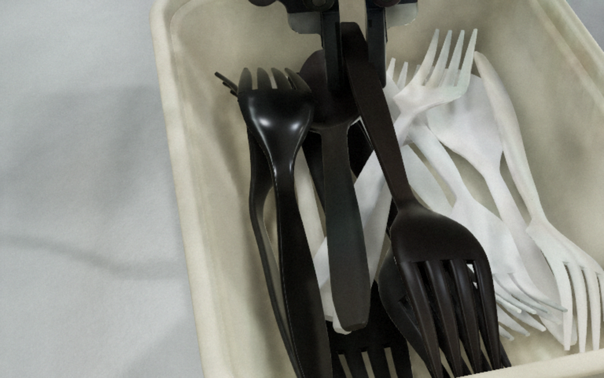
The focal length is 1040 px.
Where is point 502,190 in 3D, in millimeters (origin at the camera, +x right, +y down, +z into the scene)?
(72, 0, 372)

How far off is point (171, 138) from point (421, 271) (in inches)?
3.62

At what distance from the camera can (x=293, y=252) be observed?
0.330 meters

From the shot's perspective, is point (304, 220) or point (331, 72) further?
point (331, 72)

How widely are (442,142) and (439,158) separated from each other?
0.026m

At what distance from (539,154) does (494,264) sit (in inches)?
2.39

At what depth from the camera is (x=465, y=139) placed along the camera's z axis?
1.308 feet

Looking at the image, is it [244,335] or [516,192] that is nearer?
[244,335]

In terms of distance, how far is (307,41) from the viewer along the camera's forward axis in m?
0.426

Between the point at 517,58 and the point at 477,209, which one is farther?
the point at 517,58

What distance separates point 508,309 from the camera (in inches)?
13.14

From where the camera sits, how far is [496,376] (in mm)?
262

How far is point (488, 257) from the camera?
0.340 meters

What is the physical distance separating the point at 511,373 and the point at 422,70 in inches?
7.14

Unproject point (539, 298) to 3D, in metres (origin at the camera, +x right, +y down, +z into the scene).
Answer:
(0.073, 0.034, 0.323)

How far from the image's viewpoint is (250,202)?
14.32 inches

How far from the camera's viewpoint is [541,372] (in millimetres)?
262

